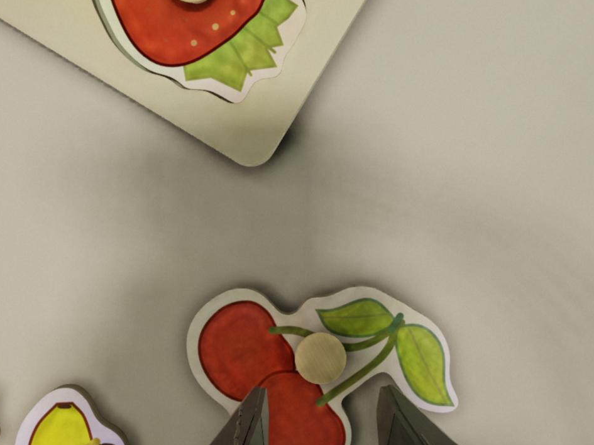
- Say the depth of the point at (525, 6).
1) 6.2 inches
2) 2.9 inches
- 1)
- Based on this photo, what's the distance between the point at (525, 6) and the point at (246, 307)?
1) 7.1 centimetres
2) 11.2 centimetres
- 2)
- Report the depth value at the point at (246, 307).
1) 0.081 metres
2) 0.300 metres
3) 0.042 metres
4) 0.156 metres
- 4)
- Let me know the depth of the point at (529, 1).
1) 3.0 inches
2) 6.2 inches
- 2)
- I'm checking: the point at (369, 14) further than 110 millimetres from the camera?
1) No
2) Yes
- 2)
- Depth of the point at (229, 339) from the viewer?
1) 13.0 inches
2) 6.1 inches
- 2)
